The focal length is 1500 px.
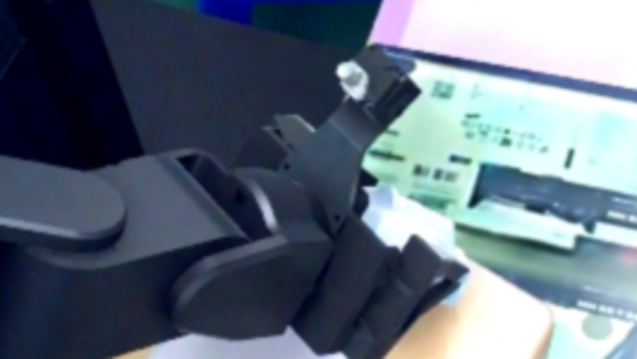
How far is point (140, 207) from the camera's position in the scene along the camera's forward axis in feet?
2.073

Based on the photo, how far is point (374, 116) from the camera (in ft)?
2.227

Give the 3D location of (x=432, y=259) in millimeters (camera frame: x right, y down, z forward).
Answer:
(53, 38, 704)

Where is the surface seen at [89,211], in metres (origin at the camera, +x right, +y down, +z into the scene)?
(-0.090, 0.013, 0.600)

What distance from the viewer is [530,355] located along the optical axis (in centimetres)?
80.5

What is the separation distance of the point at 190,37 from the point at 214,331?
1152 mm

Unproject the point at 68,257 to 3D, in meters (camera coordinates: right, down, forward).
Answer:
(-0.097, 0.030, 0.593)

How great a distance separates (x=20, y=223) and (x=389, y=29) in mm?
502

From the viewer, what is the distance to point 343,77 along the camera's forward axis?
66.7cm

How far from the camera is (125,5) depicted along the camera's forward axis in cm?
182.0

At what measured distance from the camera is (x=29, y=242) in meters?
0.587

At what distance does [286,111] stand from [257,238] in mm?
1040

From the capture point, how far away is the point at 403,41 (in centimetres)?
103.4

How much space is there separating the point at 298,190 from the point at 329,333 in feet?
0.234

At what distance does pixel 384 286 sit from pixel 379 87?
0.100 m

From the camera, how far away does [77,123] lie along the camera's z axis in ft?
5.033

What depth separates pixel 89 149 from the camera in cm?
157.1

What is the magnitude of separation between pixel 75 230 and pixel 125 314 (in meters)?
0.053
